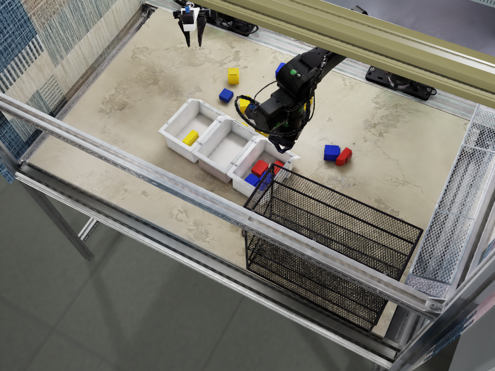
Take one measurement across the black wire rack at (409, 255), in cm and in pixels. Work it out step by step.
True size ≈ 32.8 cm
Edges: (258, 183), (411, 255)
Size in pixels = √((411 − 258)² + (255 − 183)²) = 169 px
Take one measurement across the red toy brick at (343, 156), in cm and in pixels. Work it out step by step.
True size ≈ 5.7 cm
Edges: (337, 165), (350, 149)
Size in pixels = √((350 − 337)² + (165 − 149)²) = 21 px
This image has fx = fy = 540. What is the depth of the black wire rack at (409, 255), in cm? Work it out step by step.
Depth = focal length × true size / size in pixels = 540 × 32.8 / 169 = 104.8 cm
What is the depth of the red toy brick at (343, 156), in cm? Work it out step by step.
Depth = focal length × true size / size in pixels = 540 × 5.7 / 21 = 146.6 cm
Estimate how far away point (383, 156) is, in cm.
151.1
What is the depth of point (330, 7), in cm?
49.8
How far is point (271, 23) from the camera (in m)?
0.520
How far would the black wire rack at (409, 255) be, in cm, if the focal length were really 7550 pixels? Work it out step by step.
Depth = focal length × true size / size in pixels = 7550 × 32.8 / 169 = 1465.3 cm
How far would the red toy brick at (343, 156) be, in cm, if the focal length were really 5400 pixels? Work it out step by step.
Depth = focal length × true size / size in pixels = 5400 × 5.7 / 21 = 1465.7 cm
